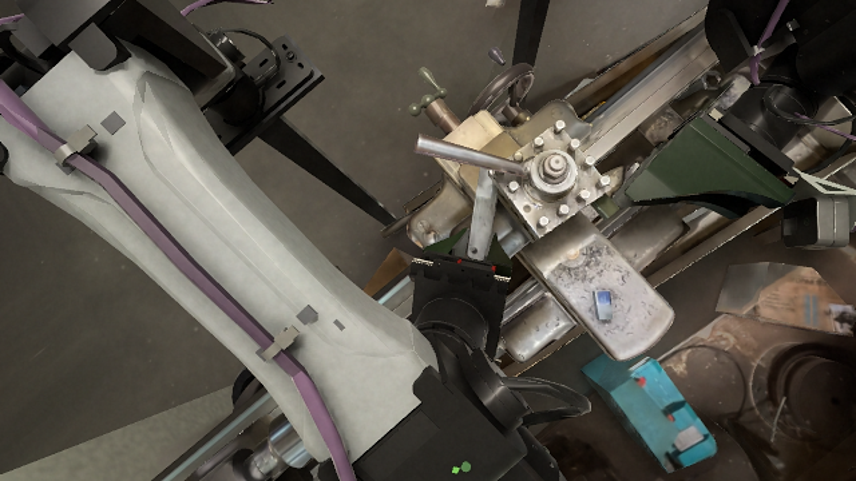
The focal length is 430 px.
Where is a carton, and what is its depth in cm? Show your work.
Position in the image: (761, 286)
Edge pixels: (783, 327), (794, 265)
Size in pixels = √((794 − 783)² + (327 − 265)²) = 63 px
Real size ≈ 20.4 cm
Distance = focal length × real size / size in pixels = 430 × 20.4 / 63 = 139.2 cm
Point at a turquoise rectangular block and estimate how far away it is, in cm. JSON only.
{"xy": [635, 385], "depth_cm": 119.5}
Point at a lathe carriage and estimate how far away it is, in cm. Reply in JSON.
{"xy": [558, 177], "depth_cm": 34.4}
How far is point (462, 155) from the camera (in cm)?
35.1
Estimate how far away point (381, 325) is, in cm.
18.4
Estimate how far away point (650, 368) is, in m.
1.196
